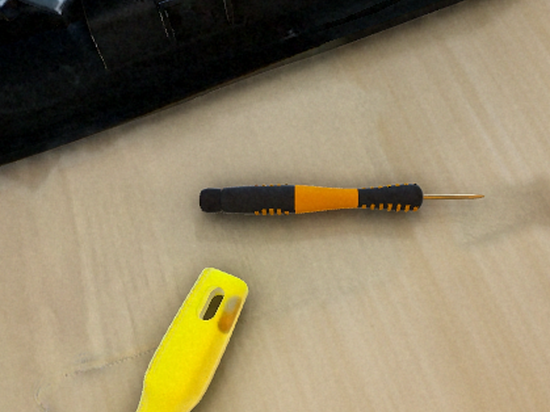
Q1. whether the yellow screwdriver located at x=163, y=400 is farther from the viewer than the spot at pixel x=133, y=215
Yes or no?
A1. no

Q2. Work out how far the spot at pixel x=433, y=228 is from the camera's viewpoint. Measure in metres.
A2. approx. 0.274 m

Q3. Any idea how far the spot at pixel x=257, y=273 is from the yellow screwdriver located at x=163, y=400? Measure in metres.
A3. approx. 0.071 m

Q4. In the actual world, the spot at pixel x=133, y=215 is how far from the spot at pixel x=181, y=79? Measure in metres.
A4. approx. 0.074 m

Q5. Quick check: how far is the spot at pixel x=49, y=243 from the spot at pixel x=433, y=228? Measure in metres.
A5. approx. 0.183 m

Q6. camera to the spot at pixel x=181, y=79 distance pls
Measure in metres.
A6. approx. 0.300 m

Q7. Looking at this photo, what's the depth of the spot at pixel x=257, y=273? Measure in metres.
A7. approx. 0.270 m

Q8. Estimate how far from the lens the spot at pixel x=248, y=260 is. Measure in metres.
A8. approx. 0.273 m

